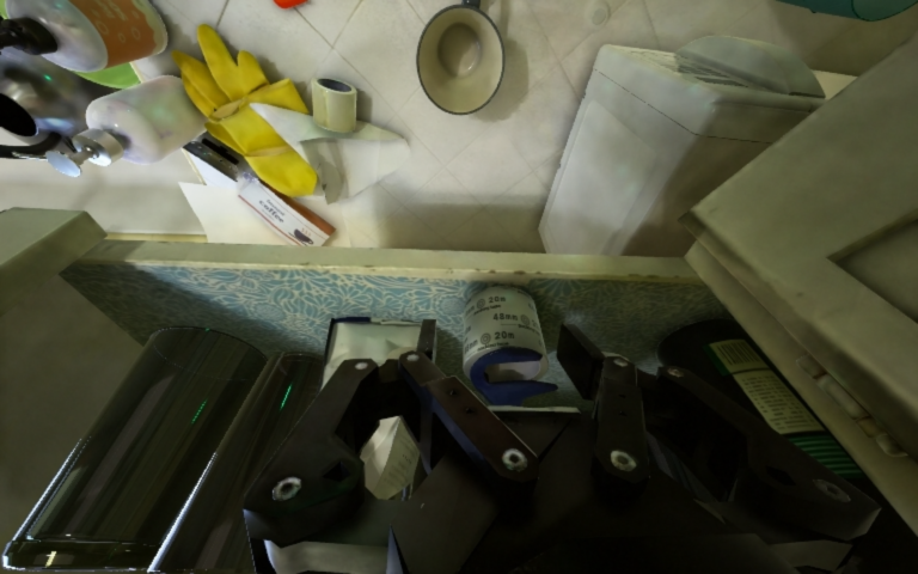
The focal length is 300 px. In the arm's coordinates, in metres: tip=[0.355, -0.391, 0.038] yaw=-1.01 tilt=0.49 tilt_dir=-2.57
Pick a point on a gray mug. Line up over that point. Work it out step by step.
Gray mug: at (470, 52)
Where the gripper would land: (487, 275)
Gap right in the picture ~ -0.002 m
Gap up in the picture ~ 0.071 m
Picture right, in the arm's axes = (cos(yaw), sin(yaw)) = (cos(-1.01), sin(-1.01)) = (0.532, -0.847)
Picture up, in the arm's axes = (-sin(yaw), cos(yaw)) = (0.847, 0.532)
Move = gap right * picture right + gap up * picture up = -0.002 * (0.532, -0.847) + 0.071 * (0.847, 0.532) = (0.059, 0.039) m
Target = tip + move = (0.355, -0.391) + (0.059, 0.039) = (0.414, -0.352) m
Distance to move = sqrt(0.059**2 + 0.039**2) = 0.071 m
Lined up before the move (within 0.02 m)? 0.071 >= 0.02, so no
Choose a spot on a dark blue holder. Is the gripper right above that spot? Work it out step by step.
Dark blue holder: at (509, 365)
Where the gripper would land: (487, 275)
Gap right in the picture ~ 0.019 m
Gap up in the picture ~ -0.049 m
Picture right, in the arm's axes = (cos(yaw), sin(yaw)) = (cos(-1.01), sin(-1.01)) = (0.532, -0.847)
Picture up, in the arm's axes = (-sin(yaw), cos(yaw)) = (0.847, 0.532)
Move = gap right * picture right + gap up * picture up = 0.019 * (0.532, -0.847) + (-0.049) * (0.847, 0.532) = (-0.031, -0.042) m
Target = tip + move = (0.355, -0.391) + (-0.031, -0.042) = (0.324, -0.433) m
Distance to move = sqrt((-0.031)**2 + (-0.042)**2) = 0.052 m
Lined up (within 0.02 m)? 0.052 >= 0.02, so no
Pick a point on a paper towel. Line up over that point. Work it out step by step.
Paper towel: at (366, 153)
Where the gripper would land: (487, 275)
Gap right in the picture ~ -0.161 m
Gap up in the picture ~ -0.072 m, after correcting for the viewing angle (in raw pixels, the point is above the landing spot)
Picture right, in the arm's axes = (cos(yaw), sin(yaw)) = (cos(-1.01), sin(-1.01)) = (0.532, -0.847)
Picture up, in the arm's axes = (-sin(yaw), cos(yaw)) = (0.847, 0.532)
Move = gap right * picture right + gap up * picture up = -0.161 * (0.532, -0.847) + (-0.072) * (0.847, 0.532) = (-0.147, 0.098) m
Target = tip + move = (0.355, -0.391) + (-0.147, 0.098) = (0.208, -0.293) m
Distance to move = sqrt((-0.147)**2 + 0.098**2) = 0.177 m
Lined up before the move (within 0.02 m)? 0.177 >= 0.02, so no
